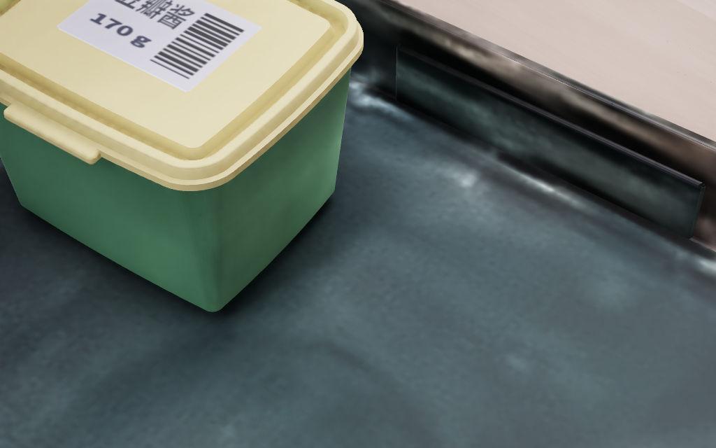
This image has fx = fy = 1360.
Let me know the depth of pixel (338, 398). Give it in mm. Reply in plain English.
The z-distance from the camera to pixel (338, 398) is 337 mm.
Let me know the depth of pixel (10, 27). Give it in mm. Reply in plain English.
The z-distance from the camera to pixel (10, 27) is 335 mm.
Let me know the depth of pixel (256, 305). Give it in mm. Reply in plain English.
The z-distance from the camera to pixel (256, 305) is 357 mm.
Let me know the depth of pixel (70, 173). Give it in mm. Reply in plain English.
The z-distance from the camera to pixel (70, 173) is 336 mm.
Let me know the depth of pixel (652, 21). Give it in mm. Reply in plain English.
The z-distance from the camera to pixel (652, 21) is 442 mm.
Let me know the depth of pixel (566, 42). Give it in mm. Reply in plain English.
The z-distance from the camera to pixel (566, 42) is 434 mm.
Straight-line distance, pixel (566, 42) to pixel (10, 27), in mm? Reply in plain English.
The 3D distance between pixel (566, 42) and pixel (10, 27) comes to 182 mm.
